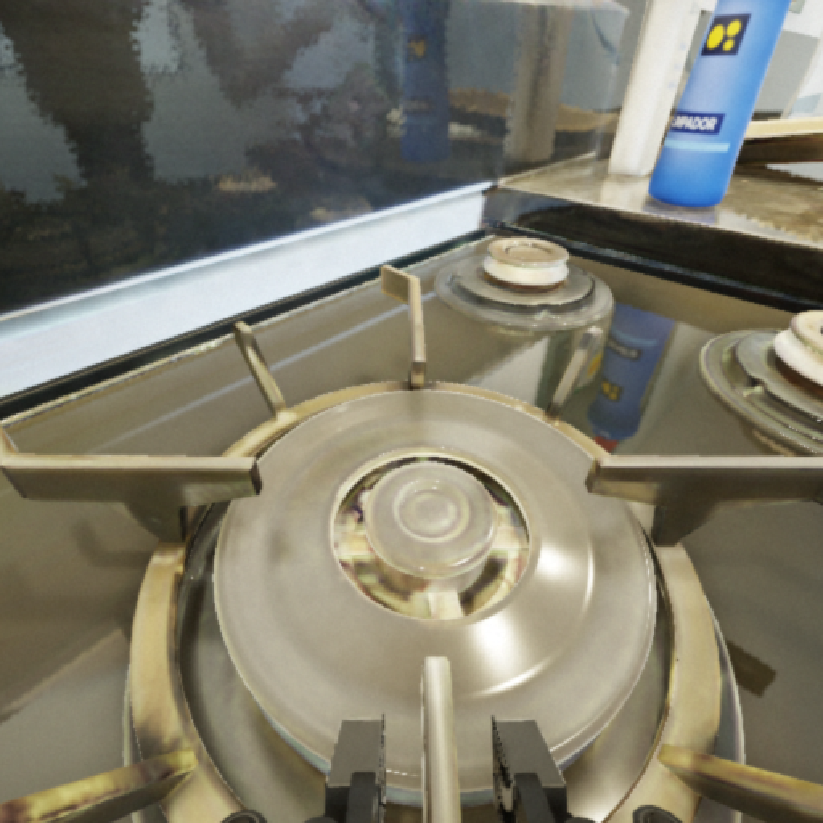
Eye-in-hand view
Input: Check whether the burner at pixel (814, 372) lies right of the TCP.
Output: Yes.
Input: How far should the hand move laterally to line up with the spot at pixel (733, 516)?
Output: Best guess: 13.5 cm to the right.
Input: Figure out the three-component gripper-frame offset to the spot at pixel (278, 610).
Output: It needs 4.2 cm to the left, 1.5 cm up and 3.0 cm forward.
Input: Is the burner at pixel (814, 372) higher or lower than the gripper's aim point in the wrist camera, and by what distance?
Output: Move 9.1 cm up.
